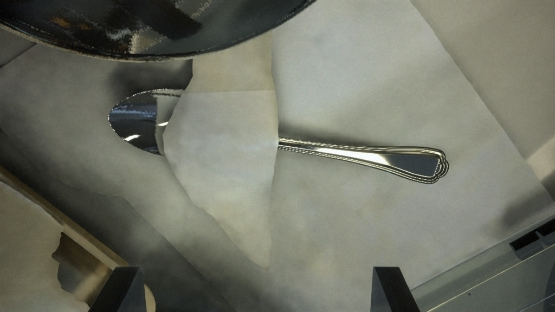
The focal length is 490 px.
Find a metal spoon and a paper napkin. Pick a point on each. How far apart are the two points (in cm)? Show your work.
Metal spoon: at (415, 169), depth: about 25.5 cm
Paper napkin: at (226, 87), depth: about 23.1 cm
Gap in the image plane: about 10.4 cm
Depth gap = 25.5 - 23.1 = 2.4 cm
Straight-line distance = sqrt(gap in the image plane^2 + depth gap^2) = sqrt(10.4^2 + 2.4^2) = 10.7 cm
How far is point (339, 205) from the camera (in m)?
0.262
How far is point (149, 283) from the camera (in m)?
0.279
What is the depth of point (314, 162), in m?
0.255
